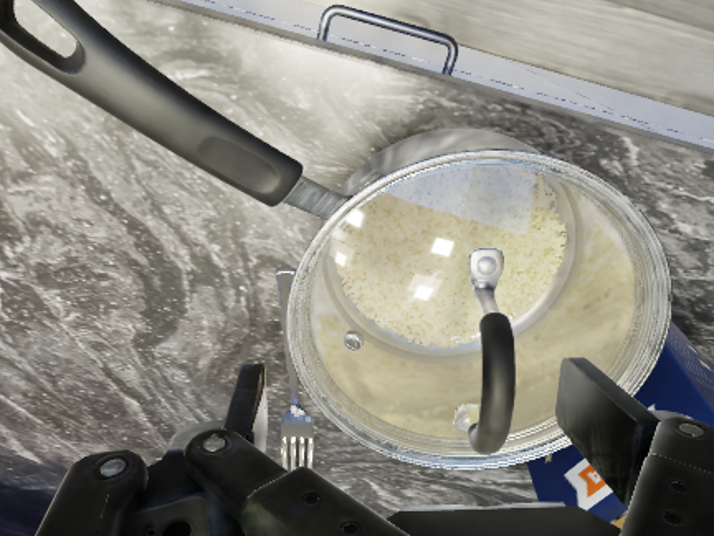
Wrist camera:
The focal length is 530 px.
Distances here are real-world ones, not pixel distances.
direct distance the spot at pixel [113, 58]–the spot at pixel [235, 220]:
0.16m.
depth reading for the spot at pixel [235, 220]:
0.34m.
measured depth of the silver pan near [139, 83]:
0.18m.
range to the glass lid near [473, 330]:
0.23m.
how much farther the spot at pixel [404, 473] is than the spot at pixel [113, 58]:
0.26m.
